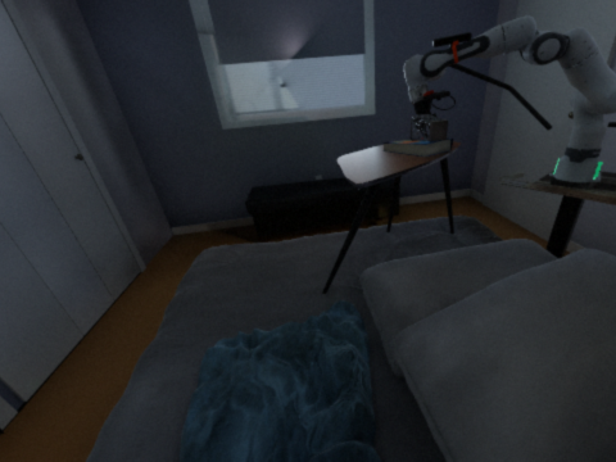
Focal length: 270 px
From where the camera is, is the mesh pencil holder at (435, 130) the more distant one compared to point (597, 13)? no
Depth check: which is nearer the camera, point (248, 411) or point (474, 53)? point (248, 411)
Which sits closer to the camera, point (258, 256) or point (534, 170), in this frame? point (258, 256)
